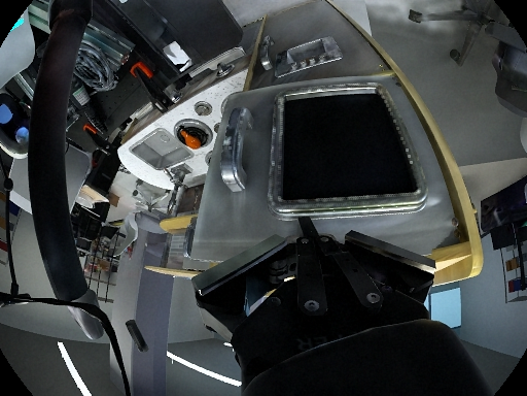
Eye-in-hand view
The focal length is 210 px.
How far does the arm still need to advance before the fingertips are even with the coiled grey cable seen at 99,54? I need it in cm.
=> 8.2 cm in the pointing direction.
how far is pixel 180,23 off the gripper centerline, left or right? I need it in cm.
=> Just about 15.3 cm left.
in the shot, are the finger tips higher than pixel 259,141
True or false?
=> False.
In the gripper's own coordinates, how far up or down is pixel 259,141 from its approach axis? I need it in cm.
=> Move 6.1 cm up.
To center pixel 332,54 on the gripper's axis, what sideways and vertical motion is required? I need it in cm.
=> It's 9.5 cm right and 22.9 cm up.
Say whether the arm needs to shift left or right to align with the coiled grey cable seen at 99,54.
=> That's left.
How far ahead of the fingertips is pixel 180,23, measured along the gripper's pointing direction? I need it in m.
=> About 0.127 m along the axis.
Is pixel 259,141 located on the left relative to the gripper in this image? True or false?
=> True.
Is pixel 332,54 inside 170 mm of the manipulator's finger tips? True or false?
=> False.
